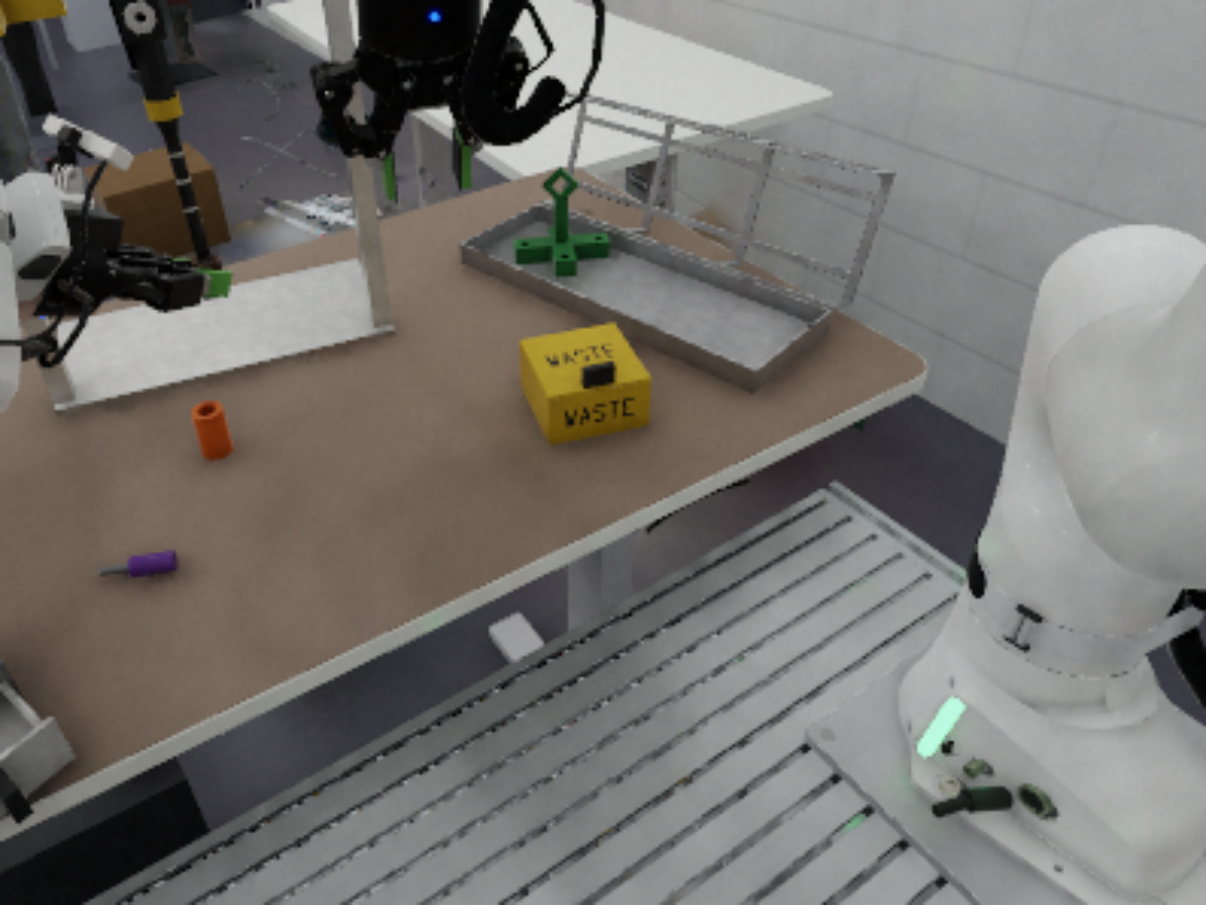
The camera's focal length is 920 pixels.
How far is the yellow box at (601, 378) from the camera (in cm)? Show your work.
Real size ≈ 11.0 cm
Edge pixels: (525, 394), (646, 370)
Size in pixels = sqrt((646 - 525)^2 + (394 - 370)^2) = 123 px
Depth = focal length * real size / size in pixels = 920 * 11.0 / 123 = 82.3 cm
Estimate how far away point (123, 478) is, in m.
0.809
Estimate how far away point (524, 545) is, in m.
0.713
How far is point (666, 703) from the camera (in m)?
0.770
